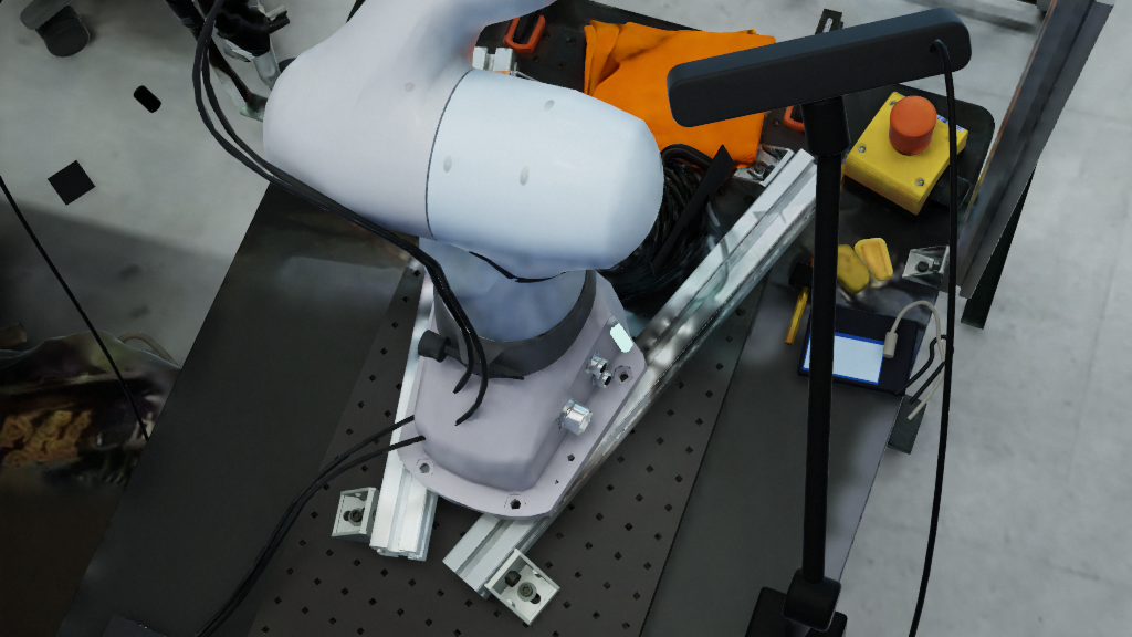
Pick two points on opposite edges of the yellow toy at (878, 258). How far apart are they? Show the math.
Actual size ≈ 3.9 cm
Edge pixels: (864, 239), (891, 275)
Size in the image = √((891 - 864)² + (275 - 239)²) = 45 px
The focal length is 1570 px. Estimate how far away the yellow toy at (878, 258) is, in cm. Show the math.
Depth = focal length · actual size / size in the image = 1570 · 3.9 / 45 = 136.1 cm
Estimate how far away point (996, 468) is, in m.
1.97
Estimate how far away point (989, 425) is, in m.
1.99
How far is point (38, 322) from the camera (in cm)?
220.0
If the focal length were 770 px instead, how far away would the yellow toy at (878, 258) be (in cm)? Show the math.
Depth = focal length · actual size / size in the image = 770 · 3.9 / 45 = 66.7 cm
